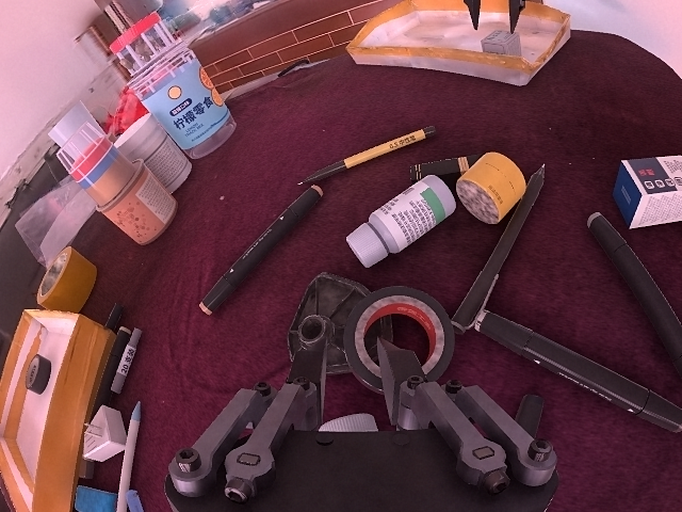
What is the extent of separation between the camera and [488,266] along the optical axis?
19.7cm

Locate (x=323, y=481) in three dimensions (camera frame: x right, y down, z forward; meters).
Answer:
(-0.004, 0.050, 0.063)

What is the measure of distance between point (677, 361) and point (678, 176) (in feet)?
0.41

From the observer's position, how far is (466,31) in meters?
0.43

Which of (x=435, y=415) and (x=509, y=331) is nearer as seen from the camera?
(x=435, y=415)

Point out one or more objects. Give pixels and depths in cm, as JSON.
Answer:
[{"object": "yellow packing tape roll", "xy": [66, 286], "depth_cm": 36.3}, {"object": "tall clear jar", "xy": [209, 118], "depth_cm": 44.1}, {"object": "white bottle", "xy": [424, 210], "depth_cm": 21.9}, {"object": "orange-brown container", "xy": [141, 201], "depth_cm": 35.6}]

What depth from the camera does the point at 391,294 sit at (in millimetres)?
188

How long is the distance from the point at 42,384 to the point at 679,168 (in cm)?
71.7

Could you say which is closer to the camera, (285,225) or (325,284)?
(325,284)

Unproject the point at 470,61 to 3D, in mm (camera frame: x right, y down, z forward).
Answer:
(152, -228, 328)

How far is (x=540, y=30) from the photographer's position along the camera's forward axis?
0.36 meters

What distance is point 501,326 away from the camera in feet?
0.55

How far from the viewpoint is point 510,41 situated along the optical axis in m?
0.31

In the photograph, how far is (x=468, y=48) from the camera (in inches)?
15.29

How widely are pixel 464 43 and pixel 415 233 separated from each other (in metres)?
0.37

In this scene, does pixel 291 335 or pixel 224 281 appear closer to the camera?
pixel 291 335

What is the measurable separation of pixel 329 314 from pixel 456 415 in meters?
0.14

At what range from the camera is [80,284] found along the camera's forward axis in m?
0.38
